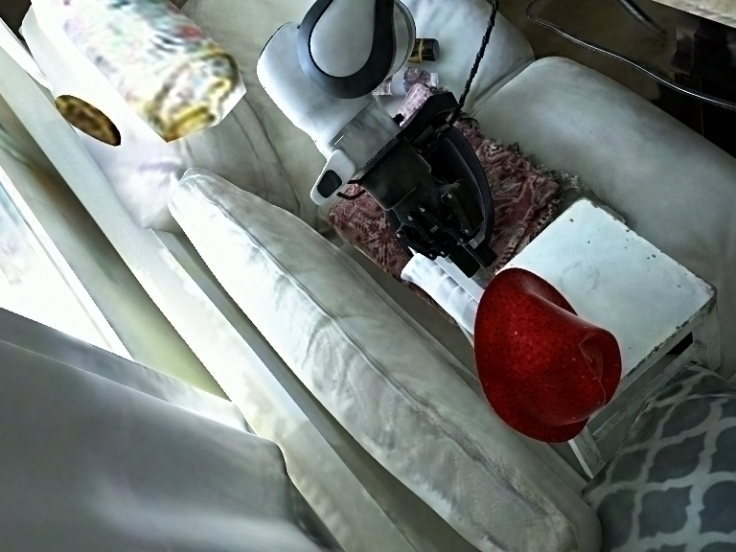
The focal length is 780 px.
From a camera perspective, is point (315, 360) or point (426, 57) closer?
point (315, 360)

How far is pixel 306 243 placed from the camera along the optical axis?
1.479 metres

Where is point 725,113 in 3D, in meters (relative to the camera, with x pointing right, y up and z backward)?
(0.867, 0.395, -1.946)

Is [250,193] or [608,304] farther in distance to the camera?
[250,193]

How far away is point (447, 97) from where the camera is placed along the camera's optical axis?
91.5 centimetres

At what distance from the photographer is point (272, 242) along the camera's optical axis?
136.5cm

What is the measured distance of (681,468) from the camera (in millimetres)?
1143

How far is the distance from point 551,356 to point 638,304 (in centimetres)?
33.2

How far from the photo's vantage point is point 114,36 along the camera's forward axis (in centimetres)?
153.7

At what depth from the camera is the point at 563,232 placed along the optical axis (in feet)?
4.185

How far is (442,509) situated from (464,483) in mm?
51

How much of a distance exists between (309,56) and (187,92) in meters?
0.764

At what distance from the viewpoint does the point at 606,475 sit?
49.27 inches

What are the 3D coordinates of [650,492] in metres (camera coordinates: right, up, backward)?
(0.411, -0.315, -1.163)

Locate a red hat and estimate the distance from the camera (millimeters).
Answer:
[536, 374], 917 millimeters

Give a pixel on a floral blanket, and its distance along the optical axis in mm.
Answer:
[198, 76], 1483 mm

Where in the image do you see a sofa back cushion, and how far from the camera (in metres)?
[433, 452], 1.119 metres

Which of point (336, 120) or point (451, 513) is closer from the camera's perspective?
point (336, 120)

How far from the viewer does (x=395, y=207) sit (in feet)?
3.067

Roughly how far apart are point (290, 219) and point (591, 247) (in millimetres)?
593
